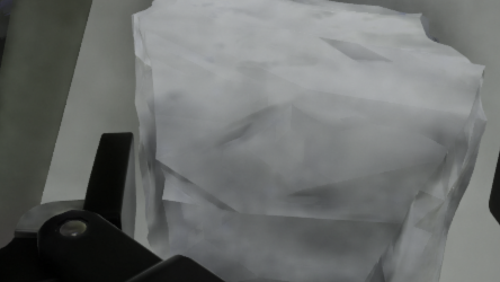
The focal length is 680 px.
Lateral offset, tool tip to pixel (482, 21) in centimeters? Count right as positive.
+5.5
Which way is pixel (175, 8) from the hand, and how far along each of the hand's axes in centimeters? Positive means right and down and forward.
[-3.3, -3.3, +0.7]
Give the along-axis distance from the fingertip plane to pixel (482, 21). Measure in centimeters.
3.3
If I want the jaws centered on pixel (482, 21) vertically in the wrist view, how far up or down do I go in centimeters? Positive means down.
-2.0
